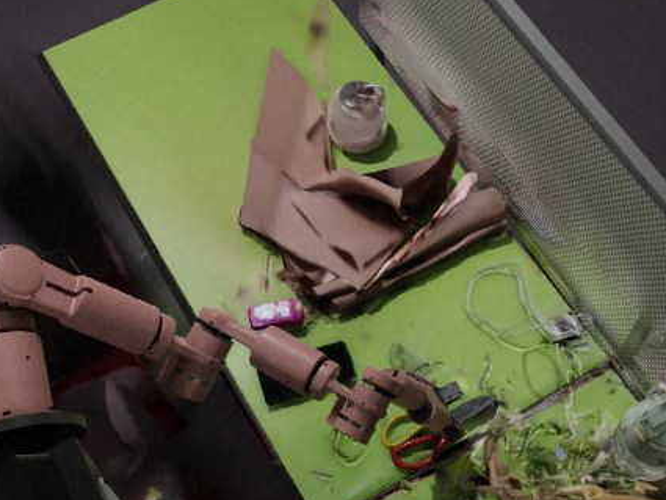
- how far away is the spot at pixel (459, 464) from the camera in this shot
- 170 centimeters.
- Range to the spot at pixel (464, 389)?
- Its depth is about 176 centimeters.
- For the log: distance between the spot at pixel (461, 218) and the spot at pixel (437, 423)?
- It's about 47 centimeters.
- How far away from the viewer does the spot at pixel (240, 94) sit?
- About 212 centimeters from the camera.
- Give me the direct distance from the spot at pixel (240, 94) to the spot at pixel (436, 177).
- They're about 48 centimeters apart.
